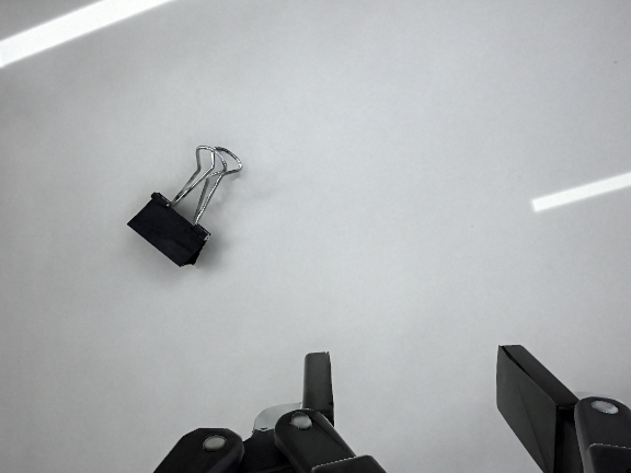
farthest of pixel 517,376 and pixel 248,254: pixel 248,254
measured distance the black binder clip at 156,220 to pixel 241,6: 10.6 centimeters
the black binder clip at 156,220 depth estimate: 24.1 centimeters
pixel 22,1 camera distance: 25.9 centimeters
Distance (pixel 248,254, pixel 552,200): 13.7 centimeters
